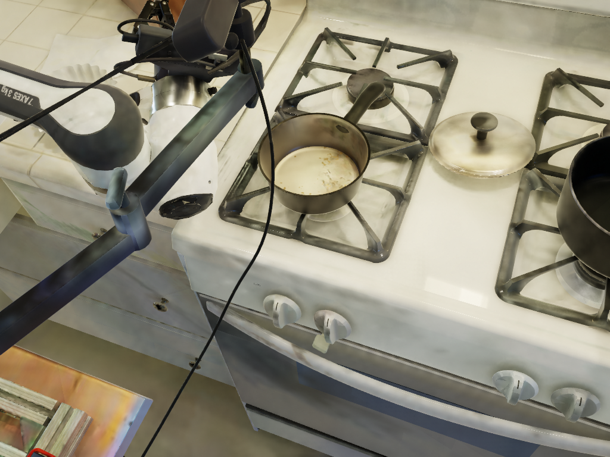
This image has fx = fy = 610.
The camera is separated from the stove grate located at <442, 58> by 1048 mm.
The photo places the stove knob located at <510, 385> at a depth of 782 mm.
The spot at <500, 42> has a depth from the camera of 1063 mm.
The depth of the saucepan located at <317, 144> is 925 mm.
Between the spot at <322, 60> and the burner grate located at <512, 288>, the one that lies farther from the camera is the spot at <322, 60>.
